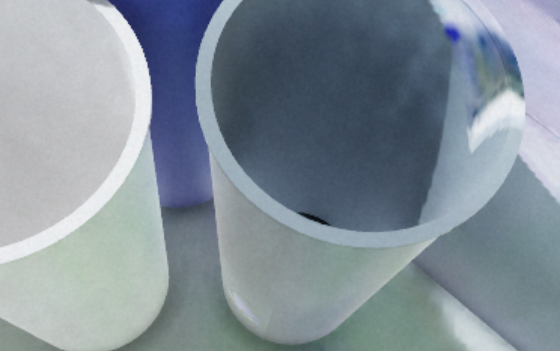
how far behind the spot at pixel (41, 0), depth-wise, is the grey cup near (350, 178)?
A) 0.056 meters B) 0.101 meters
B
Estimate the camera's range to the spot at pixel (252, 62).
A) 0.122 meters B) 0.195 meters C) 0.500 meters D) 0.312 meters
B
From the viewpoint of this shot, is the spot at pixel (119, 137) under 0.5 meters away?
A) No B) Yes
B
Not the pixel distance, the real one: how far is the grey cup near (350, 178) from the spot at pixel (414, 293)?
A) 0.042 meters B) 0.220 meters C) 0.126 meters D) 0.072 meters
D
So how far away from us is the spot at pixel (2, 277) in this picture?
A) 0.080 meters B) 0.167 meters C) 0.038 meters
B
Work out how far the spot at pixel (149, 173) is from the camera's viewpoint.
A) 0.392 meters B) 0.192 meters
B
